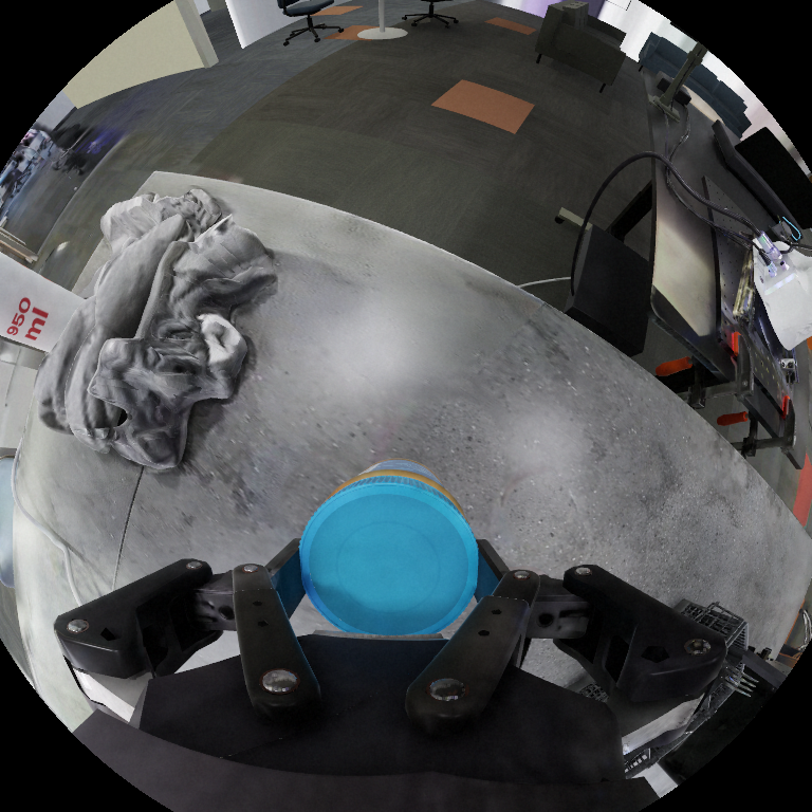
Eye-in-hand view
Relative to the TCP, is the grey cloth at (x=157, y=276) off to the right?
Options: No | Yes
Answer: No
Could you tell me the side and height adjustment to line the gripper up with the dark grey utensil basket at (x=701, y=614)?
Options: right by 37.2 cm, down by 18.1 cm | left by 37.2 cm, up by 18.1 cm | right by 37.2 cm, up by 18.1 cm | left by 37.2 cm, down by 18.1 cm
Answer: right by 37.2 cm, down by 18.1 cm
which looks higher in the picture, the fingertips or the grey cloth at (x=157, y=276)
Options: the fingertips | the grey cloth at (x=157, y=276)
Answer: the grey cloth at (x=157, y=276)
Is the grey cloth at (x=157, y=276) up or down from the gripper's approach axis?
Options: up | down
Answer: up
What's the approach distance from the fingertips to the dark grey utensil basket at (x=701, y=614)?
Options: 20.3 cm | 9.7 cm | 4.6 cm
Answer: 9.7 cm
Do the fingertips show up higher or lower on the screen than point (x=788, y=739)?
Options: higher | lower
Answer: higher
